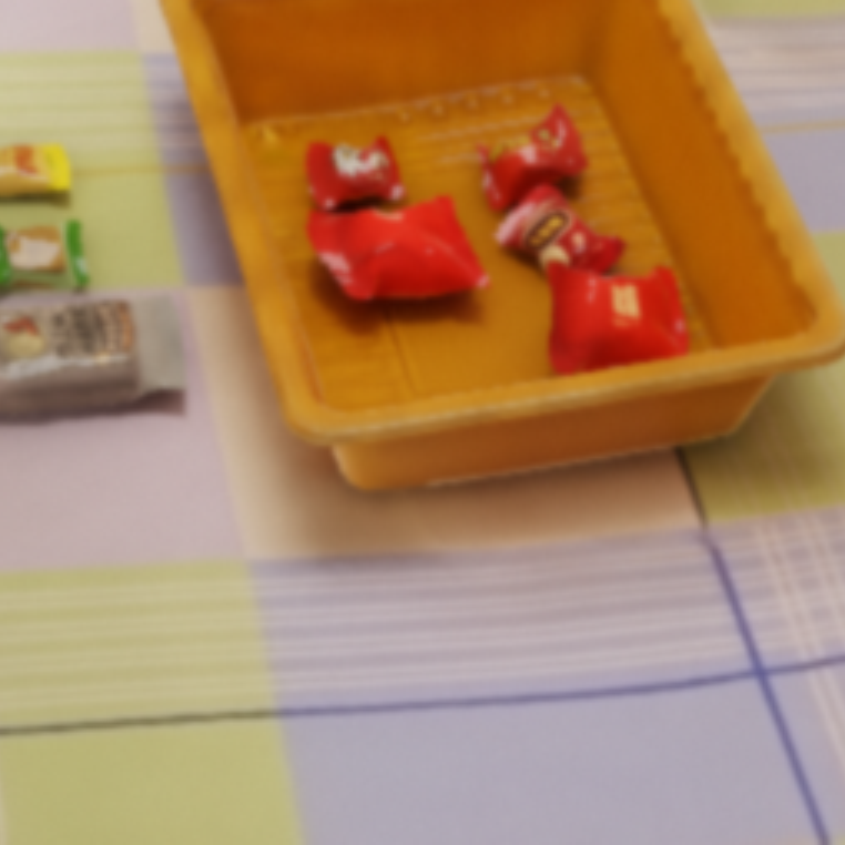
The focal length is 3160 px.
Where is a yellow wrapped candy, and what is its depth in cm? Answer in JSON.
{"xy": [51, 164], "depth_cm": 122.1}
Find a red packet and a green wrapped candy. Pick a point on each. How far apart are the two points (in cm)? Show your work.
Red packet: at (434, 261), depth ≈ 116.9 cm
Green wrapped candy: at (34, 264), depth ≈ 117.1 cm
Offset across the image ≈ 14.8 cm
Depth offset = 117.1 − 116.9 = 0.2 cm
Total distance = √(offset across the image² + depth offset²) = √(14.8² + 0.2²) = 14.8 cm
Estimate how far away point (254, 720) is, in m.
1.032
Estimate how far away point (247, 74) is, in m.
1.252
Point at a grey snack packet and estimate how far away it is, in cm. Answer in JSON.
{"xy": [44, 350], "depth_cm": 112.4}
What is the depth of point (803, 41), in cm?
133.9
